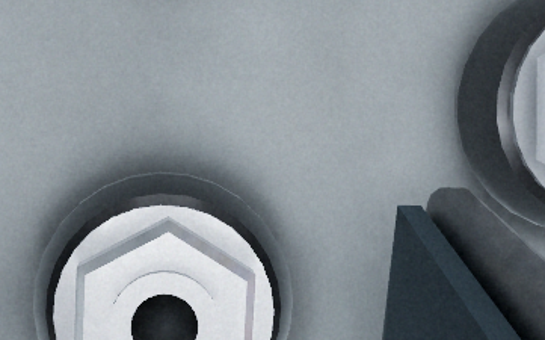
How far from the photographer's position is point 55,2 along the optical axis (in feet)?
0.338

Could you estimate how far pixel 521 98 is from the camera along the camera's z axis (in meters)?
0.100

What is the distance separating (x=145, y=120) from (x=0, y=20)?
2.0cm

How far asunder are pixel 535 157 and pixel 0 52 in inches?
2.39

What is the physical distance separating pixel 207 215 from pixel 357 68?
2.6 cm

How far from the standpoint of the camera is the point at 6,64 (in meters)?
0.103

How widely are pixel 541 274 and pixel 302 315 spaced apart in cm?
5.1

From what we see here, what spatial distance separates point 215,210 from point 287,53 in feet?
0.070

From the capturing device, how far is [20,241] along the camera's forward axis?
104 mm

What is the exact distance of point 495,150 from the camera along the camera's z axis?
0.339 ft

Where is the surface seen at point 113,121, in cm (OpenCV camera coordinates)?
(-1.8, -0.6, 10.5)

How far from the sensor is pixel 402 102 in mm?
109

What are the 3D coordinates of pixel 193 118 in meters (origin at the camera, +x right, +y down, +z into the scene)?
(-0.009, -0.006, 0.106)

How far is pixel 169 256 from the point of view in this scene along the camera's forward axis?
0.092 meters

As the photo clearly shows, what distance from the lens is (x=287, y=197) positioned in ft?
0.355

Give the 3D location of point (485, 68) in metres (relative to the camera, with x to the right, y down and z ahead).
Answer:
(0.024, -0.011, 0.104)

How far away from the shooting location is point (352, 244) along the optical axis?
110mm
